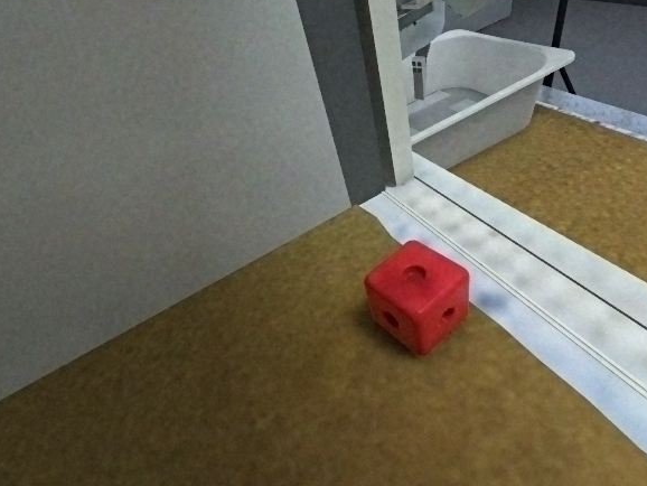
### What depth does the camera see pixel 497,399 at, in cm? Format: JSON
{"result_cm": 15.3}

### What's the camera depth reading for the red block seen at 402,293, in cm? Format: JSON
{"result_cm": 15.9}

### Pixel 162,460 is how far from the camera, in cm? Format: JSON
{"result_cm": 16.8}

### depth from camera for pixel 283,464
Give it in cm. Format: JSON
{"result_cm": 15.5}

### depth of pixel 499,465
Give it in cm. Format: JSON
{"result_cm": 13.7}

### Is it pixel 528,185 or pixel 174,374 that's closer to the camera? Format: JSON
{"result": "pixel 174,374"}

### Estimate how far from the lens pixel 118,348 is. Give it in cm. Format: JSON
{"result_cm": 22.3}

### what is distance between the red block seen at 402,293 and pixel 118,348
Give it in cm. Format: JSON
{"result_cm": 17.2}

